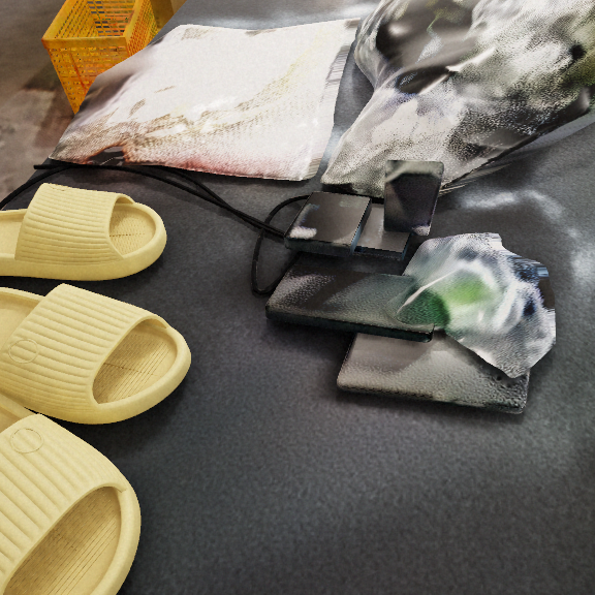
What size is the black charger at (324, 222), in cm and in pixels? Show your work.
Real size ~ 7.7 cm
Endpoints: (294, 218), (363, 228)
Size in pixels = sqrt((363 - 294)**2 + (228 - 218)**2) = 70 px
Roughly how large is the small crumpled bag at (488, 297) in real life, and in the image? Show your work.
Real size ~ 16.5 cm
Endpoints: (411, 259), (555, 331)
Size in pixels = sqrt((555 - 411)**2 + (331 - 259)**2) = 161 px
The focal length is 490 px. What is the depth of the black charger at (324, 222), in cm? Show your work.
Distance = focal length * real size / size in pixels = 490 * 7.7 / 70 = 53.9 cm
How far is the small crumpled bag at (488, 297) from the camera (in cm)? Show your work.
Distance = focal length * real size / size in pixels = 490 * 16.5 / 161 = 50.2 cm
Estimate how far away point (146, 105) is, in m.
0.712
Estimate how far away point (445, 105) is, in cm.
59.1
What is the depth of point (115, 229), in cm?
53.8
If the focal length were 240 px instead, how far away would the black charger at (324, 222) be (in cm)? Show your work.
Distance = focal length * real size / size in pixels = 240 * 7.7 / 70 = 26.4 cm
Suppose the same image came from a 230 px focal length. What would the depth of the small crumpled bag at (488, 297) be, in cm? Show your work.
Distance = focal length * real size / size in pixels = 230 * 16.5 / 161 = 23.6 cm
